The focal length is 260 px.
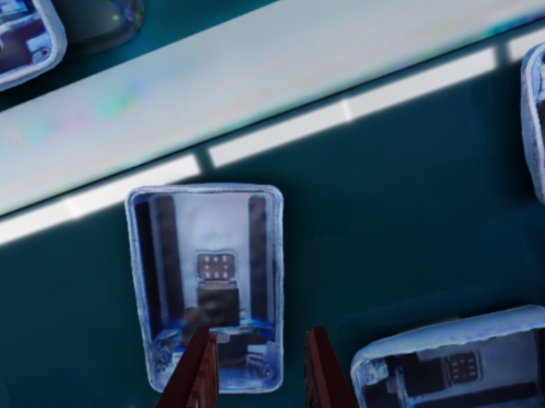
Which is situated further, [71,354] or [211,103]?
[71,354]

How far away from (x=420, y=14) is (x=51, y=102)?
0.153 meters

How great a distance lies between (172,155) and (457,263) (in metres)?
0.146

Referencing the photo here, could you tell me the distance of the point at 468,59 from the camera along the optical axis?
11.2cm

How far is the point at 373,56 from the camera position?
4.19 inches

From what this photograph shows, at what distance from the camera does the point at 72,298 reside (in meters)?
0.135

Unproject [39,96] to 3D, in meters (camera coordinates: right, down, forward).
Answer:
(-0.100, -0.046, 0.113)

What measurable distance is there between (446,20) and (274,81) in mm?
70

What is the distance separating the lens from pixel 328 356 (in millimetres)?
71

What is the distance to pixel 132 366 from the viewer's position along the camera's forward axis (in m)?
0.143

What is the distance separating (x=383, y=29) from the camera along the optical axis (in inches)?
4.11

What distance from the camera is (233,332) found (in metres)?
0.130

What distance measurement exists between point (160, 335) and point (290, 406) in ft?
0.275

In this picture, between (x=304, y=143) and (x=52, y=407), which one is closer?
(x=304, y=143)

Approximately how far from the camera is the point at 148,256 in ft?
0.390

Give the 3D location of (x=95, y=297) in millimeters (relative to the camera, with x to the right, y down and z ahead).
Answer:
(-91, 48, 135)

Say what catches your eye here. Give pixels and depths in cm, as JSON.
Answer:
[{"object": "blue white product", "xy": [202, 246], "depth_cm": 12.6}]
